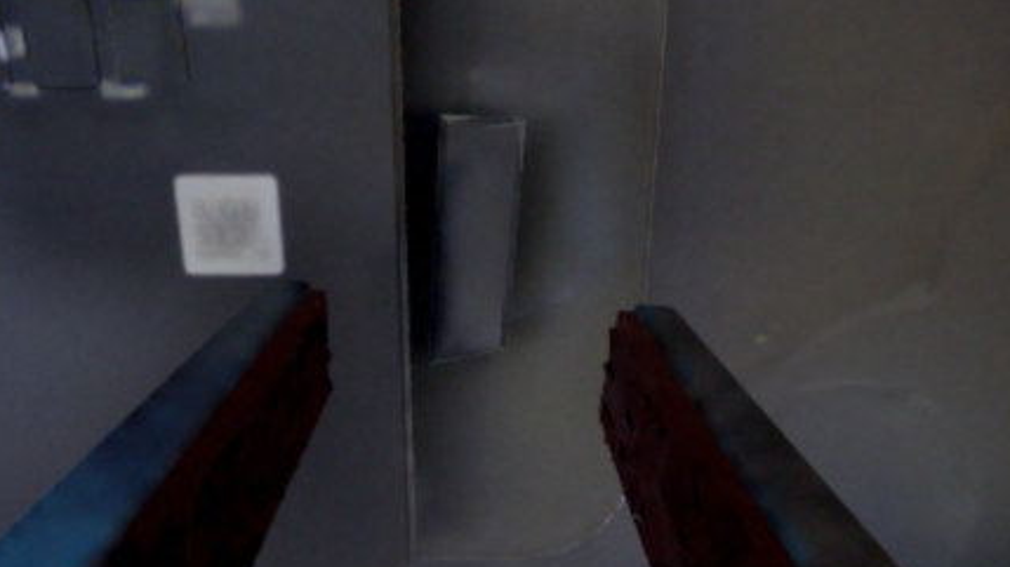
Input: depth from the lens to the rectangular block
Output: 10.5 centimetres.
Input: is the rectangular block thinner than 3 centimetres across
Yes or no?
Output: Yes.
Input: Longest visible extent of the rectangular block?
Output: 4.8 centimetres.
